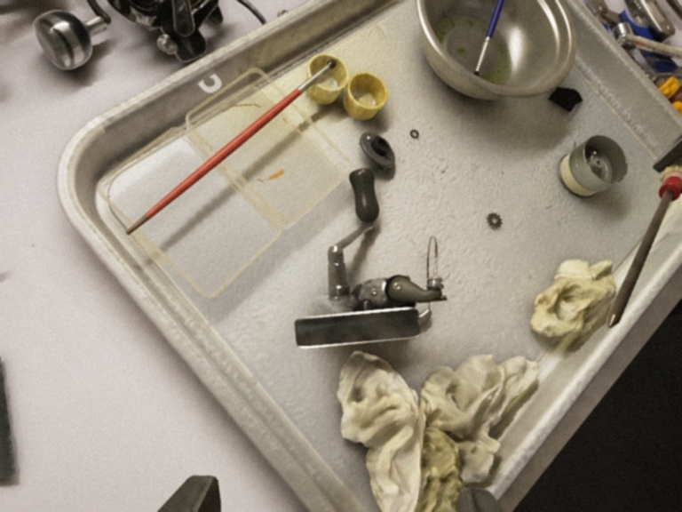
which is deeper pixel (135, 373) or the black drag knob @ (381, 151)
the black drag knob @ (381, 151)

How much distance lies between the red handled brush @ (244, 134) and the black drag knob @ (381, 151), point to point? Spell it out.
ninety-six millimetres

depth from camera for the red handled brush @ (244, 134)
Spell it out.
three hundred thirty-five millimetres

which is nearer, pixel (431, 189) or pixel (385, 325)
pixel (385, 325)

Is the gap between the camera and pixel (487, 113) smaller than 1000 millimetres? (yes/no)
yes

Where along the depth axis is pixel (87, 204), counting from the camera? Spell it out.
three hundred sixteen millimetres

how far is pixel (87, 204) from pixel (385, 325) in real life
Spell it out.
one hundred ninety-three millimetres

